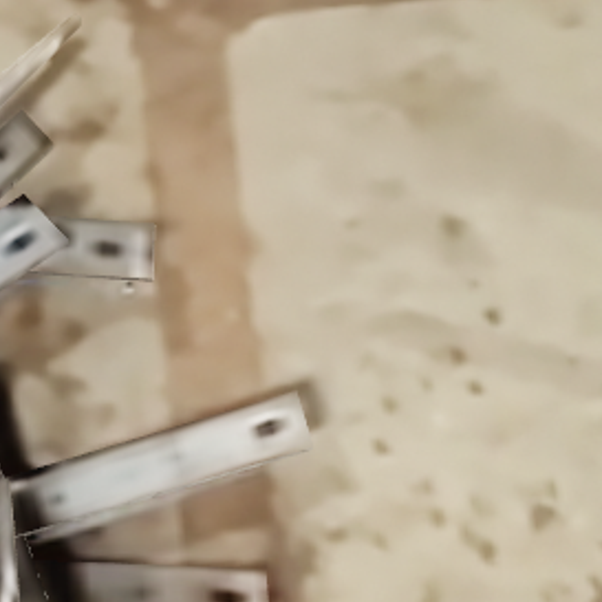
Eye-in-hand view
**Question:** Guess how far point (459, 539) is from the lens. Roughly is fine.
**Answer:** roughly 64 cm

**Question:** Checking: how far is point (131, 179) from my camera right now? Roughly is fine.
**Answer:** roughly 69 cm

**Question:** I want to know how far point (20, 404) is from the camera. Roughly is fine.
**Answer:** roughly 65 cm

**Question:** What's the range from the camera to point (67, 212)? Roughly is fine.
**Answer:** roughly 69 cm

